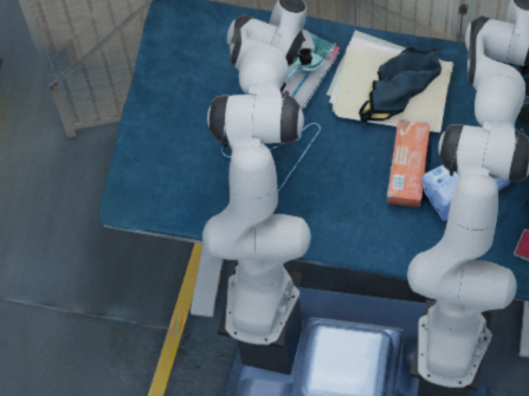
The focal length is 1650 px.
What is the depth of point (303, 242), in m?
3.902
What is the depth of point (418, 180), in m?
4.335
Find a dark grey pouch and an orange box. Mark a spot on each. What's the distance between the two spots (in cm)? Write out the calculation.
Dark grey pouch: at (384, 98), depth ≈ 443.4 cm
Orange box: at (408, 171), depth ≈ 434.7 cm
Difference in the image plane ≈ 20.4 cm
Depth difference = 443.4 - 434.7 = 8.7 cm
Straight-line distance = √(difference in the image plane² + depth difference²) = √(20.4² + 8.7²) = 22.2 cm
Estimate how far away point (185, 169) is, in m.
4.414
